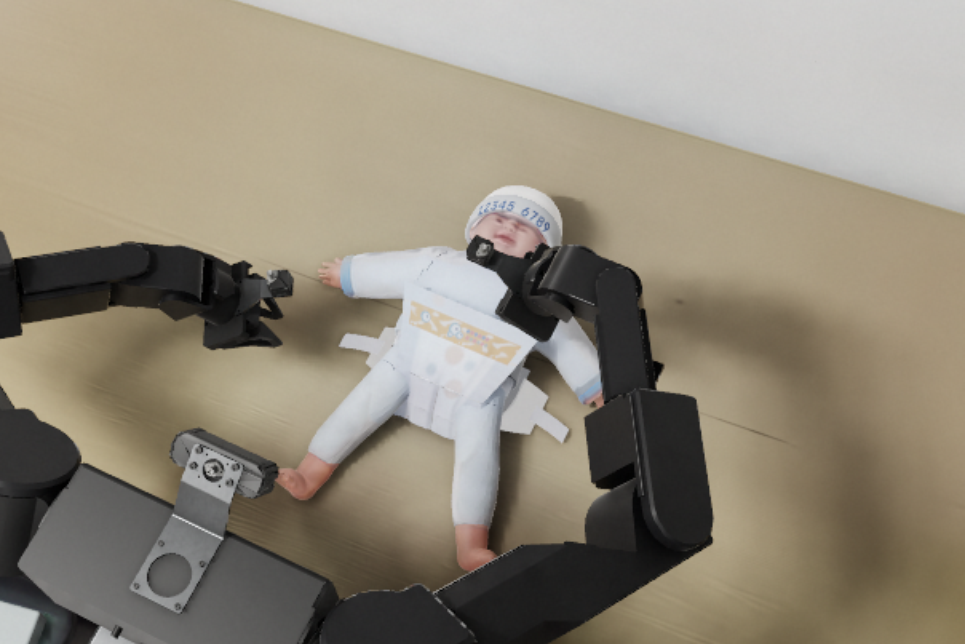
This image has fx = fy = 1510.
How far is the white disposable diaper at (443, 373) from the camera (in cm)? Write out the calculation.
Physical span ≈ 17.1 cm
Edges: (422, 426), (471, 308)
Span in pixels = √((471 − 422)² + (426 − 308)²) = 128 px
Distance from the camera = focal length × physical span ÷ span in pixels = 1510 × 17.1 ÷ 128 = 201.7 cm
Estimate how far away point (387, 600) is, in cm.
134.1
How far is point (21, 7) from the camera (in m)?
2.295
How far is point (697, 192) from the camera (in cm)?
209.9
